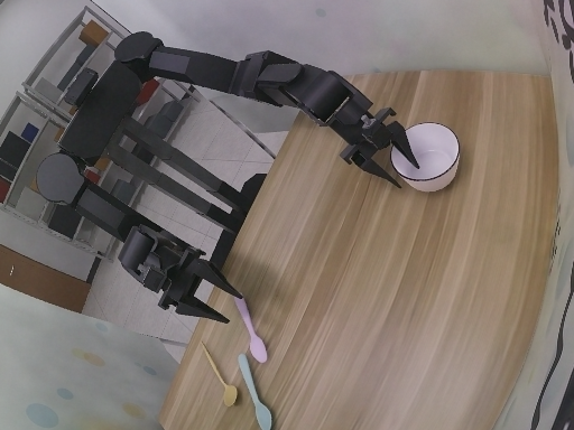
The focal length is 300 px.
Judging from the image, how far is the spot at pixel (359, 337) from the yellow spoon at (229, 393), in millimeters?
Around 280mm
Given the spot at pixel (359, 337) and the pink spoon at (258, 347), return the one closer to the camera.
The spot at pixel (359, 337)
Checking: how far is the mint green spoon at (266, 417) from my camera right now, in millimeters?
Around 426mm
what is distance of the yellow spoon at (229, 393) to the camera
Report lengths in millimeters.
Around 488mm
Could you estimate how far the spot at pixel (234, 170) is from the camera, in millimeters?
Around 2133mm
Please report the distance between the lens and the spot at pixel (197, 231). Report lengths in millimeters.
Around 2079mm
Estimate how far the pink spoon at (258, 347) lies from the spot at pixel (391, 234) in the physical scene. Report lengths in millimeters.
Around 302mm
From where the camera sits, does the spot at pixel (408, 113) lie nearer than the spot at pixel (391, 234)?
No
